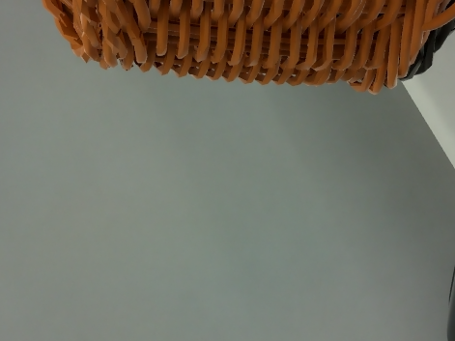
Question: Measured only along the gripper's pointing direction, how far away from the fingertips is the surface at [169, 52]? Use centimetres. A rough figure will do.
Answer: 13

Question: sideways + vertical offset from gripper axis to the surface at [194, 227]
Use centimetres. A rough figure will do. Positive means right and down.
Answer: (-1, 14)

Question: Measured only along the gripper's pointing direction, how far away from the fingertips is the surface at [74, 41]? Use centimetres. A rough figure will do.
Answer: 14

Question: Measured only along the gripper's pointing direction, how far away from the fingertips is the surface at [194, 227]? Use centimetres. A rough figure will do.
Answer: 28

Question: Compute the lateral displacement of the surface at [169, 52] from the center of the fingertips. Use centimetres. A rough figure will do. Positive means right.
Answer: -1

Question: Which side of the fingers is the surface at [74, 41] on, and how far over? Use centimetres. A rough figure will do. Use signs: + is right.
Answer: -4

